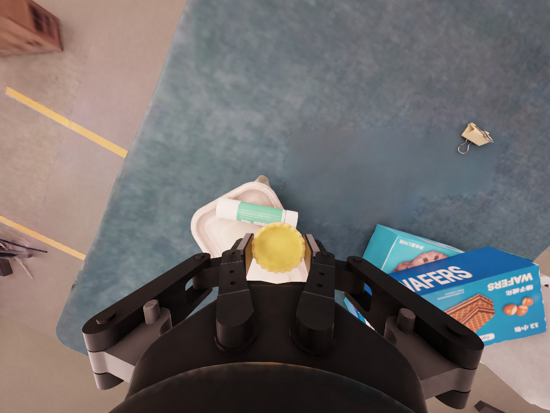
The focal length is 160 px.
Prompt: Looking at this photo, is the yellow fluted cup at (x=276, y=247) or the binder clip at (x=472, y=135) farther from where the picture was taken?
Response: The binder clip.

Prompt: Compute the depth of the light blue cookie box at (x=396, y=246) in camera coordinates. I need it in cm.
Response: 23.3 centimetres.

Prompt: Compute the depth of the point at (x=427, y=84) in camera coordinates. I need it in cm.
Response: 23.9 centimetres.

Prompt: Which sits closer to the camera, the point at (x=181, y=318) or the point at (x=491, y=59), in this frame?
Response: The point at (x=181, y=318).

Prompt: Tell me the distance from the viewpoint to the point at (x=515, y=166). I need it in cm.
Response: 25.6 centimetres.

Prompt: Estimate the distance from the camera to the point at (x=436, y=320). I need it in cm.
Response: 6.0 centimetres.

